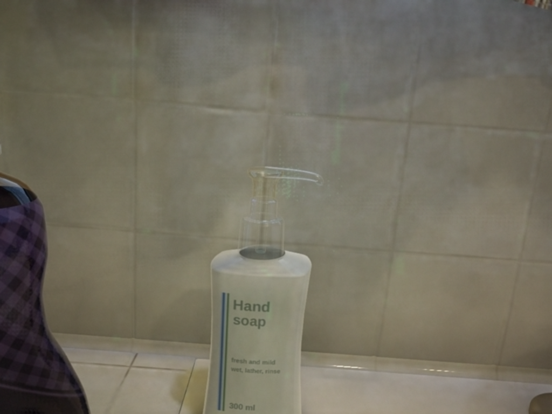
Operator: Looking from the camera, how much further away is the white soap pump bottle located at (259, 357) than pixel (58, 384)?
(1) 5.7 inches
(2) 12.2 inches
Robot: (1)
Operator: What's the length of the vector from pixel (229, 334) to the white soap pump bottle located at (259, 357)?
Robot: 1.1 inches
Operator: What distance is there between pixel (227, 406) and pixel (289, 293)?
(1) 3.9 inches
(2) 1.9 inches
Robot: (1)
Operator: Roughly how far is pixel (277, 271) from pixel (58, 384) in the actual scene?
(1) 3.3 inches
(2) 12.8 inches
(3) 1.7 inches
(4) 6.5 inches
Robot: (4)
Operator: How far into the scene is pixel (291, 295), counting from the camera?
(1) 14.5 inches
(2) 44.3 inches
(3) 30.5 inches
(4) 21.0 inches
Robot: (1)
Operator: From where this photo was taken, how far away is pixel (227, 406)?
(1) 7.2 inches
(2) 1.6 inches
(3) 15.4 inches
(4) 3.4 inches
Robot: (3)
Operator: Quick sanity check: pixel (250, 359) more than 30 inches out from the camera?
(1) No
(2) Yes
Robot: (1)
Operator: What depth does the camera see pixel (277, 271) at?
(1) 14.4 inches
(2) 1.7 inches
(3) 7.0 inches
(4) 3.4 inches
Robot: (1)
